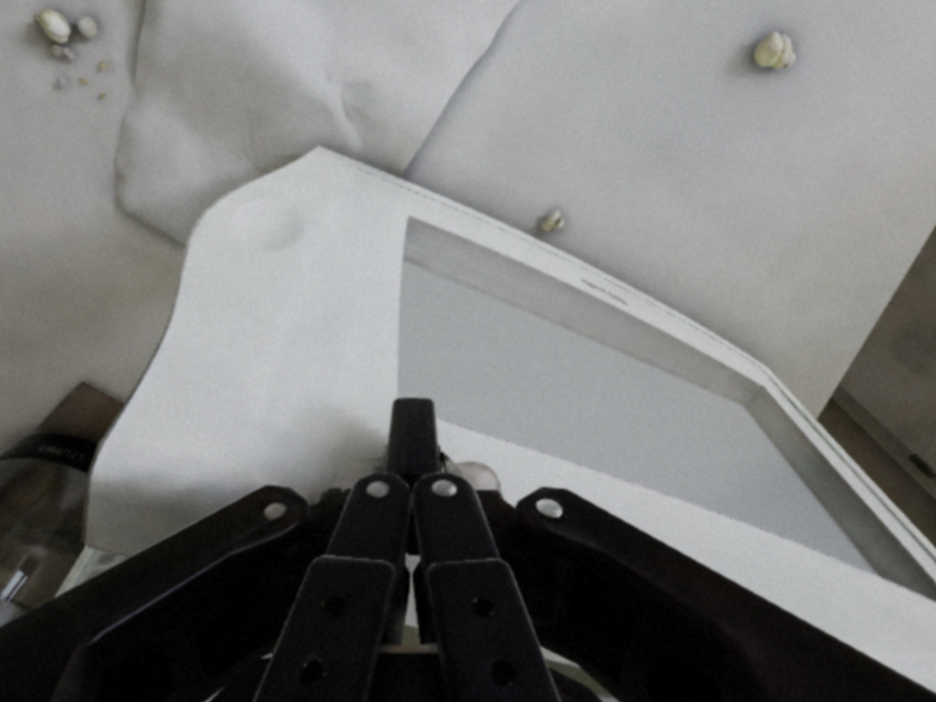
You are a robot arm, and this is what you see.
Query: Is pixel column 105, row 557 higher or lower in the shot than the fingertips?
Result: Lower.
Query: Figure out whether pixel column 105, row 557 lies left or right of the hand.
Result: Left.
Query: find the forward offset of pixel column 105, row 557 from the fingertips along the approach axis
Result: 0.110 m.
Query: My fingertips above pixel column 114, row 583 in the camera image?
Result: Yes.
